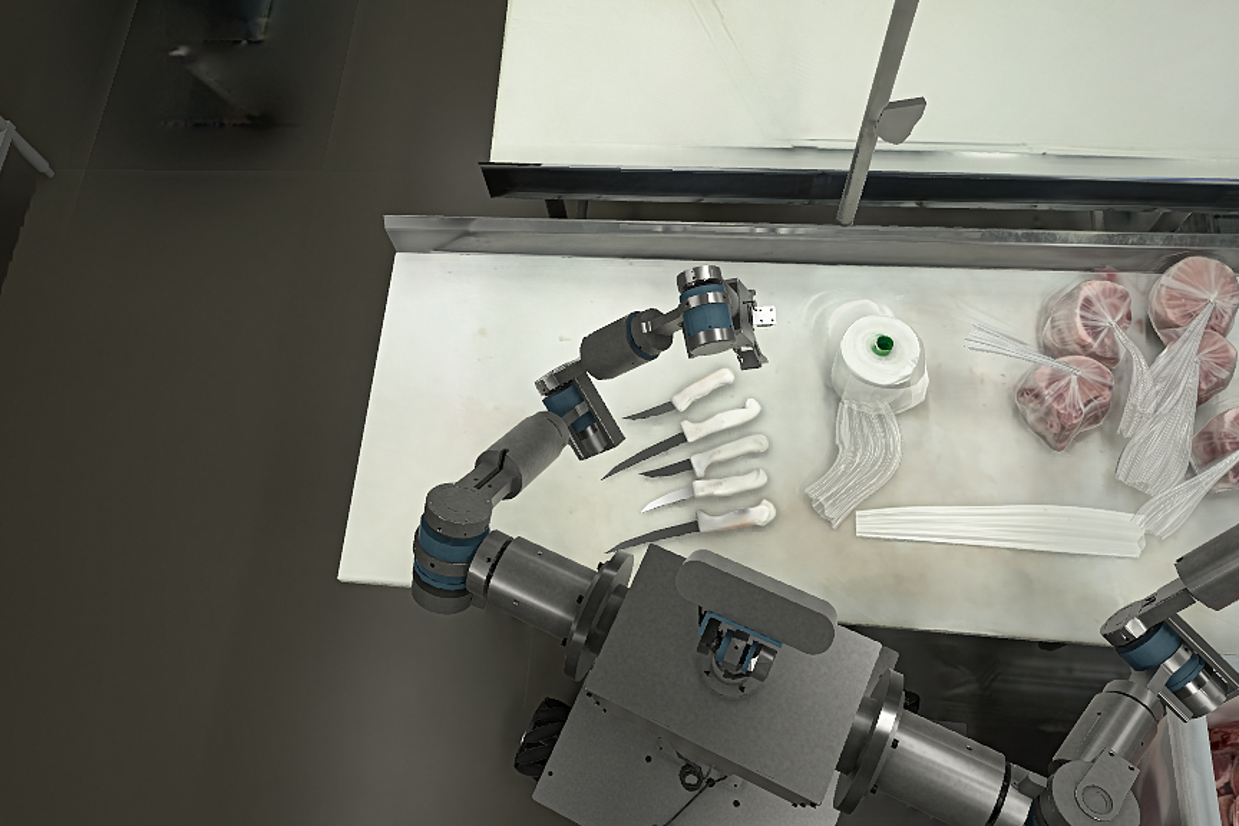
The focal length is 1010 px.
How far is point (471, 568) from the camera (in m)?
1.240
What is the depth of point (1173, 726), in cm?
139.7
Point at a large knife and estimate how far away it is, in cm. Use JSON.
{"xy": [746, 415], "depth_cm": 173.4}
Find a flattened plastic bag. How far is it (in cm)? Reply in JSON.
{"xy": [985, 525], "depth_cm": 161.0}
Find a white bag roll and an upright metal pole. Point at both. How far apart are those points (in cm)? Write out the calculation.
White bag roll: at (882, 353), depth ~ 163.8 cm
Upright metal pole: at (892, 124), depth ~ 147.0 cm
Gap across the image ~ 32.7 cm
Depth gap = 163.8 - 147.0 = 16.8 cm
Total distance = sqrt(gap across the image**2 + depth gap**2) = sqrt(32.7**2 + 16.8**2) = 36.8 cm
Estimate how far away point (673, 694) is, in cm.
109.5
